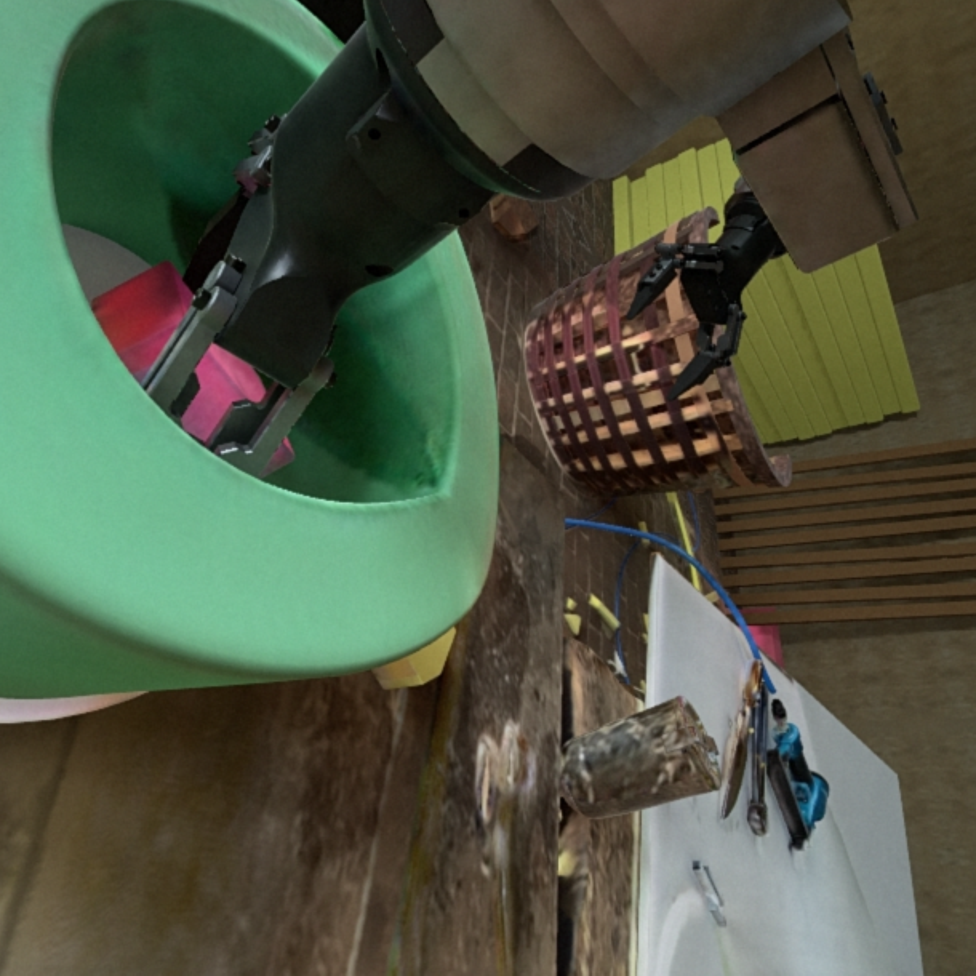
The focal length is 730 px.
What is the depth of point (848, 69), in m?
0.142
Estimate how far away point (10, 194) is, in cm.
14.5
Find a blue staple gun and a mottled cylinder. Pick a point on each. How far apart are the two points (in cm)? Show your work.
Blue staple gun: at (800, 792), depth ~ 114.8 cm
Mottled cylinder: at (645, 775), depth ~ 62.6 cm
Gap across the image ~ 46.0 cm
Depth gap = 114.8 - 62.6 = 52.2 cm
Distance = sqrt(gap across the image**2 + depth gap**2) = sqrt(46.0**2 + 52.2**2) = 69.6 cm
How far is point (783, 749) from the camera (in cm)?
111.6
